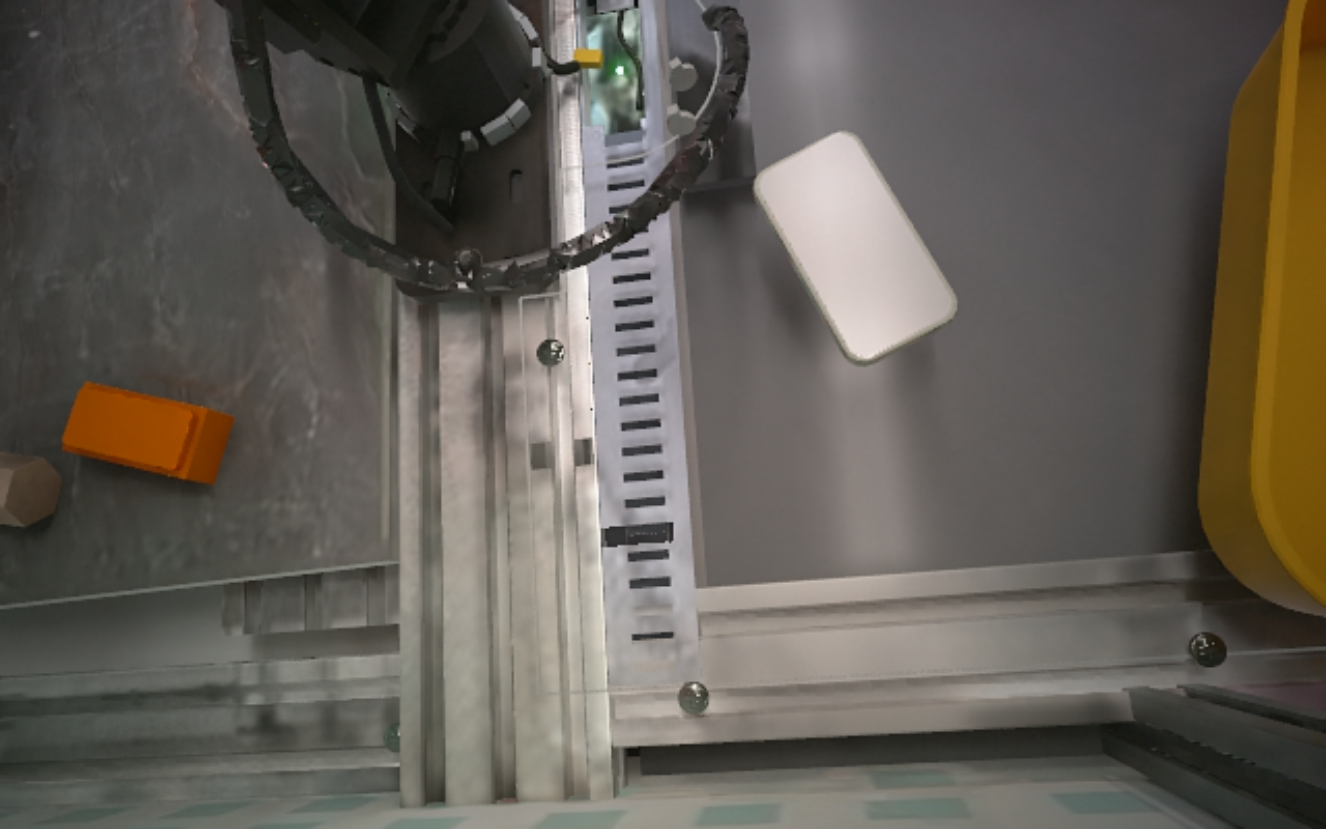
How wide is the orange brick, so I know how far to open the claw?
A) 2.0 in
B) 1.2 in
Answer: B)
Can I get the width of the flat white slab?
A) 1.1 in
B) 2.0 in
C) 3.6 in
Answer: B)
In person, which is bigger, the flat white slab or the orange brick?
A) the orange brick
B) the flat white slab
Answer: B)
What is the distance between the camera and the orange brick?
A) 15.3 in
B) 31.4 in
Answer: A)
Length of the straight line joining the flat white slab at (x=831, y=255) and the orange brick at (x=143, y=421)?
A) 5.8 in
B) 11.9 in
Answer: B)
